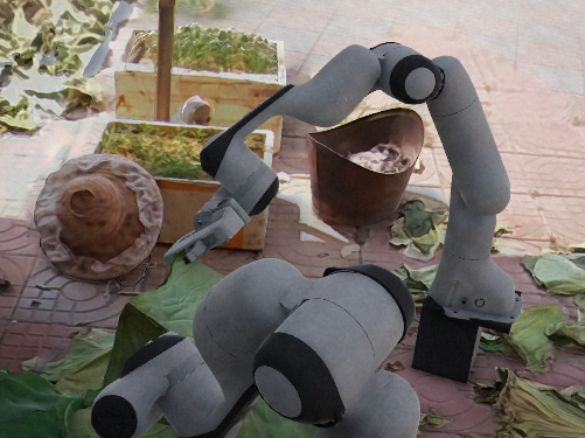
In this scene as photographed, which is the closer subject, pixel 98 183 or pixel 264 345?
pixel 264 345

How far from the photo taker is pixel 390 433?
108.7 centimetres

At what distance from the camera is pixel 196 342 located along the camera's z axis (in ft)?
4.048

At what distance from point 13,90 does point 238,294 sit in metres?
2.777

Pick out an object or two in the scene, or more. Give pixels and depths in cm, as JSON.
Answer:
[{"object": "scattered wilted leaves", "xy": [512, 394], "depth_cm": 225.2}, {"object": "wilted leaf", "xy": [548, 279], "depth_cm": 282.6}, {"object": "brown pot", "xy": [387, 144], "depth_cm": 325.3}, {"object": "brown hat", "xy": [99, 242], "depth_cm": 263.9}, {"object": "green leaf", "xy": [93, 357], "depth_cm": 228.5}]

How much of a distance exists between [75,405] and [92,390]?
0.242ft

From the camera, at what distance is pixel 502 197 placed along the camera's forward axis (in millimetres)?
2121

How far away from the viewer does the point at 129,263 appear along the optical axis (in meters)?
2.647

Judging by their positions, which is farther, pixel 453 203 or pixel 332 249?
pixel 332 249

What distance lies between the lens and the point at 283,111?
79.70 inches

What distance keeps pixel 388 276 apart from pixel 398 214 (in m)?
2.025

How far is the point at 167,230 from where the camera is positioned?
282.7 cm

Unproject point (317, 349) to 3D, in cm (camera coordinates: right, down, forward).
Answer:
(2.6, 13.9, 104.1)

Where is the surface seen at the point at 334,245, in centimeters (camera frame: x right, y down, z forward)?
(12.6, 8.1, 293.8)

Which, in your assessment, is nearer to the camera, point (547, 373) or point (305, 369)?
point (305, 369)

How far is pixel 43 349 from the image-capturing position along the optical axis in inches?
94.46

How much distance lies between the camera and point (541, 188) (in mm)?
3376

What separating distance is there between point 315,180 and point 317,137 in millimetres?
149
